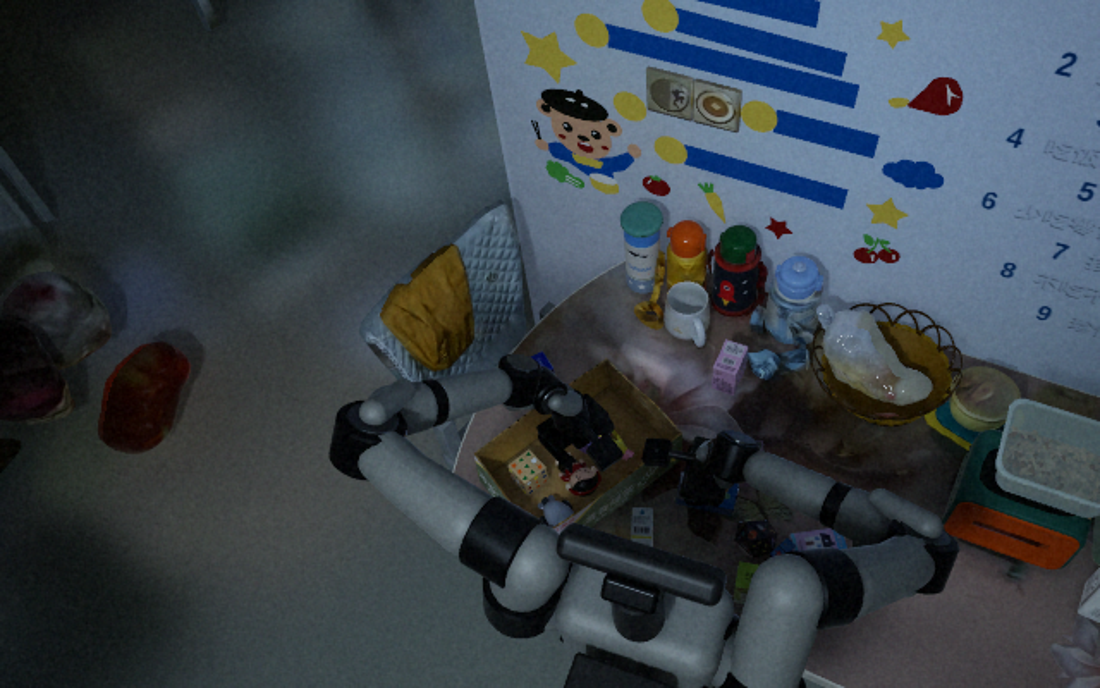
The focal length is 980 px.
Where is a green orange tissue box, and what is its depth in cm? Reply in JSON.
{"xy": [989, 511], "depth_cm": 150.5}
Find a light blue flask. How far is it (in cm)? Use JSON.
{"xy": [782, 320], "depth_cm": 180.9}
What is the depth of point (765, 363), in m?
1.793
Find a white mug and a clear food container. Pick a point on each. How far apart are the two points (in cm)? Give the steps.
White mug: at (686, 319), depth ≈ 183.2 cm
Clear food container: at (1052, 454), depth ≈ 145.8 cm
Gap across the image ≈ 53.7 cm
Depth gap = 183.2 - 145.8 = 37.4 cm
Distance = √(gap across the image² + depth gap²) = √(53.7² + 37.4²) = 65.4 cm
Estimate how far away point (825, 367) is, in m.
1.765
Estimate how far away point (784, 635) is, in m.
1.046
